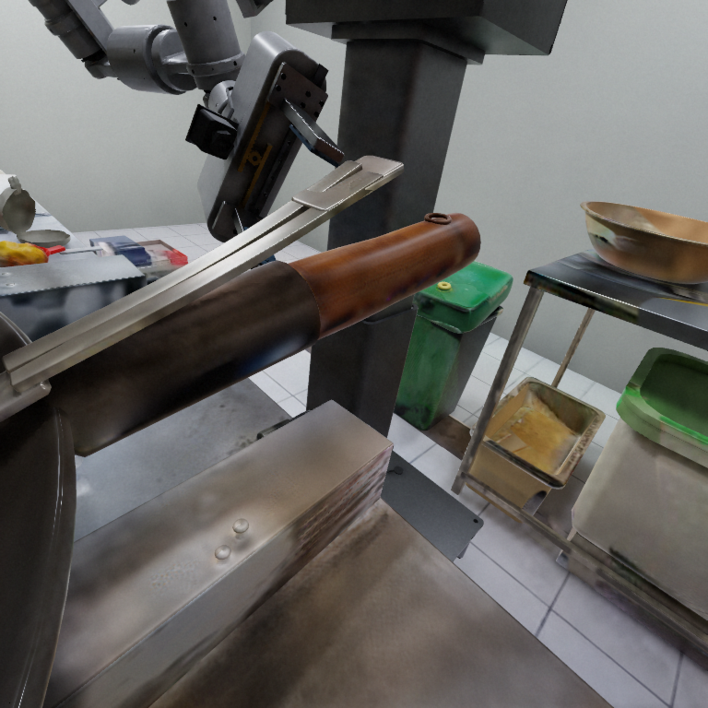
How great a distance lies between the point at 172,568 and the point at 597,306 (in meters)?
1.017

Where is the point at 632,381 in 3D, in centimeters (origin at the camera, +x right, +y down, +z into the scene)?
(72.0, 7.0, 100.1)

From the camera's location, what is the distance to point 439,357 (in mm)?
1484

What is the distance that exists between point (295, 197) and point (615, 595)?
1500 mm

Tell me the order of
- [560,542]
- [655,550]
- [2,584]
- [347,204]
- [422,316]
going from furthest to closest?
[422,316], [560,542], [655,550], [347,204], [2,584]

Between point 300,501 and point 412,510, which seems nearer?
point 300,501

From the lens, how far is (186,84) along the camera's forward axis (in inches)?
19.03

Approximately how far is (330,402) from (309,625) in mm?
160

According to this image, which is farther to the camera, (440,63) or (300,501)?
(440,63)

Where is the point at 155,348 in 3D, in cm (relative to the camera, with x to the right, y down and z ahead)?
(-5.7, -0.1, 11.1)

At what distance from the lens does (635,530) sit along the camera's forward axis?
39.95 inches

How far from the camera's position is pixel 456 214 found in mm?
218

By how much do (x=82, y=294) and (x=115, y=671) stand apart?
415 mm

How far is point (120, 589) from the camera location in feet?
0.633

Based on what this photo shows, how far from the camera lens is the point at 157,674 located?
198mm

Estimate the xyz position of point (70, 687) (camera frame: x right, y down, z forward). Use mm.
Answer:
(-117, 138, 160)

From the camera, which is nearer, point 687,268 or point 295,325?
point 295,325

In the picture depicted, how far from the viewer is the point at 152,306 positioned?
102 mm

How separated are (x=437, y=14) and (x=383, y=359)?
18.24 inches

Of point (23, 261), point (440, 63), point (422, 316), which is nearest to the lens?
point (440, 63)

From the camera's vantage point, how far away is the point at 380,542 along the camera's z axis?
306mm

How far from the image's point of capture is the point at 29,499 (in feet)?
0.256

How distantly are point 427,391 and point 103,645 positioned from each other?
1.477 m
